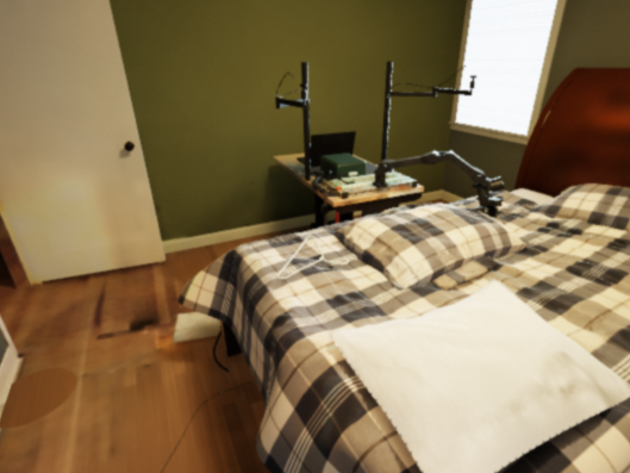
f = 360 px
In this image, is the white pillow @ column 426, row 374 over 100 cm away from the camera?
[a] Yes [b] No
b
In this image, is the plaid pillow @ column 409, row 236 over 90 cm away from the camera?
[a] Yes [b] No
a
In this image, is the spot at column 341, row 394 over 40 cm away from the camera?
[a] Yes [b] No
a
In this image, is the spot at column 513, row 323 over 200 cm away from the camera?
[a] Yes [b] No
b
